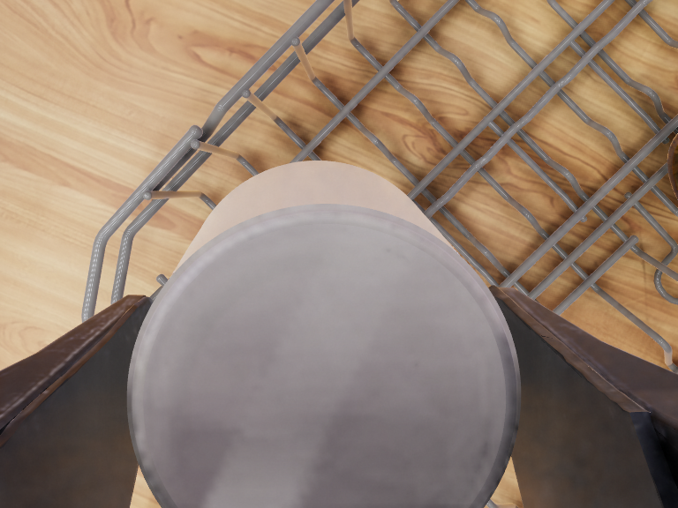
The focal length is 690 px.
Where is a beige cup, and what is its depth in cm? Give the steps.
Pixel: (390, 349)
Edge pixels: (138, 334), (511, 334)
Size in the image = 511 − 138 = 373 px
Actual size ≈ 5.6 cm
Depth = focal length × actual size / size in the image = 690 × 5.6 / 373 = 10.4 cm
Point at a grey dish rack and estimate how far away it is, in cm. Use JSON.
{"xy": [152, 187], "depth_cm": 28.7}
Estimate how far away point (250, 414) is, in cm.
10.5
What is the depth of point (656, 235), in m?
0.373
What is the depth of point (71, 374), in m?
0.102
